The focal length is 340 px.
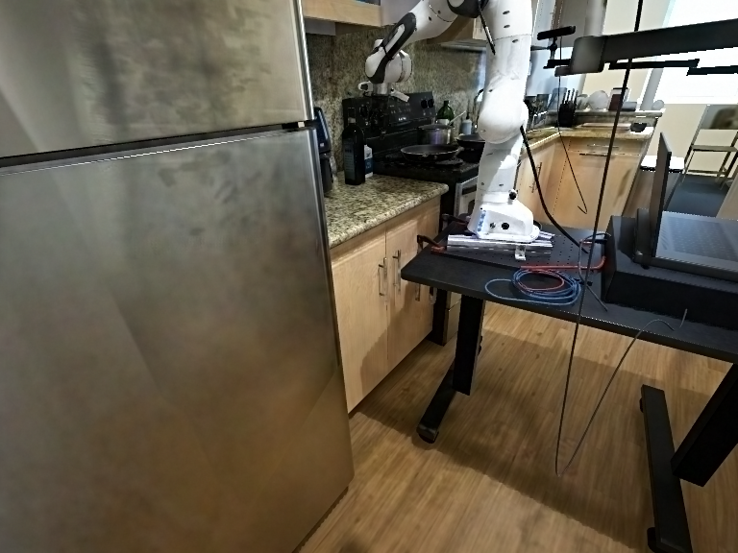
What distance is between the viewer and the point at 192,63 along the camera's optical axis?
1.499 ft

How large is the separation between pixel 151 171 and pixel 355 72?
4.910 feet

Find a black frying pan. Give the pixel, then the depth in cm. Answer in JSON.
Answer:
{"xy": [438, 151], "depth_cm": 172.6}

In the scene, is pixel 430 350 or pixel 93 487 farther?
pixel 430 350

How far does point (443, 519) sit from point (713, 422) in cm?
87.9

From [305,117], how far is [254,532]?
3.218 feet

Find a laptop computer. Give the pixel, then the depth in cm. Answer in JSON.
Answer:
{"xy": [667, 242], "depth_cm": 84.9}

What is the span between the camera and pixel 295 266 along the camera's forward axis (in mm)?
703

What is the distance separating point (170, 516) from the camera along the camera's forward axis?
25.21 inches

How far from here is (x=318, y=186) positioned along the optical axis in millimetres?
692

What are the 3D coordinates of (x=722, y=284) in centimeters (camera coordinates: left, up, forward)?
(-76.0, -1.8, 72.4)

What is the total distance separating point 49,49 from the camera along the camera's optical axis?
354 mm

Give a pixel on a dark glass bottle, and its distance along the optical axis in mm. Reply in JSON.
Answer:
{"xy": [351, 146], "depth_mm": 1412}

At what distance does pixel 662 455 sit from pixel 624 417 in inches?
11.20

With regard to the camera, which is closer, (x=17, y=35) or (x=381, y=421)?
(x=17, y=35)

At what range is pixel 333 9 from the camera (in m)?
1.150

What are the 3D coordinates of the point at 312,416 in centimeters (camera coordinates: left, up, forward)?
(15.1, -37.4, 90.0)

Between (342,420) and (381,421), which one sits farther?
(381,421)

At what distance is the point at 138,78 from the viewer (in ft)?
1.368

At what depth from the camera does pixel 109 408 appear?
19.71 inches
